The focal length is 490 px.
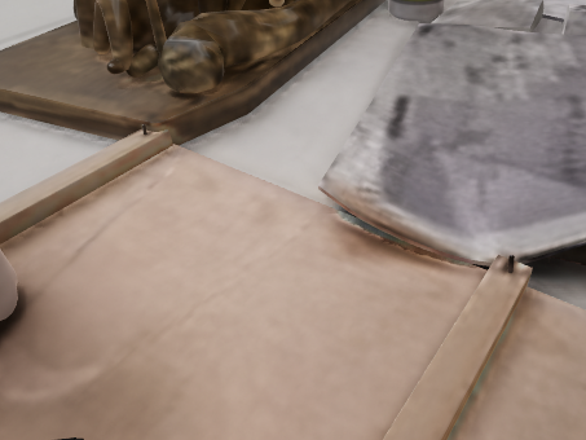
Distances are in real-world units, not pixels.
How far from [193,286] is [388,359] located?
114mm

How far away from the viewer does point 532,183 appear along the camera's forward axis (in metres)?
0.298

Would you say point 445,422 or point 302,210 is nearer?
point 445,422

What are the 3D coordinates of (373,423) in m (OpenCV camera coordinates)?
(0.034, 0.086, 0.201)

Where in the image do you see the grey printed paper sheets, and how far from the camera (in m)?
(510, 102), 0.394 m

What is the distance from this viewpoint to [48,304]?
0.895 feet

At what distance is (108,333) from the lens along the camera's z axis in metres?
0.254

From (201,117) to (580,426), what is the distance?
331mm

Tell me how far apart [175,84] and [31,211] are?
15.1 centimetres

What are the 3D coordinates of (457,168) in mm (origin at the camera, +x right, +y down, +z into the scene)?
(115, -36, 331)

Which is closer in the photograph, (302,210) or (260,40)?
(302,210)

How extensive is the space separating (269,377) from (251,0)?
1.403 ft

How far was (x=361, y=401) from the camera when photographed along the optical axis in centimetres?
20.9

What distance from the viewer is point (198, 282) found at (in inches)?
10.82

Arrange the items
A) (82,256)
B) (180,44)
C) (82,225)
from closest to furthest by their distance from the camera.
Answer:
1. (82,256)
2. (82,225)
3. (180,44)

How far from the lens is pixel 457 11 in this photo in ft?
1.859

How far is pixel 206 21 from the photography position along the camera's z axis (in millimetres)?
415

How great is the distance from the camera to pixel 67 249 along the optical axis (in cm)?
30.7
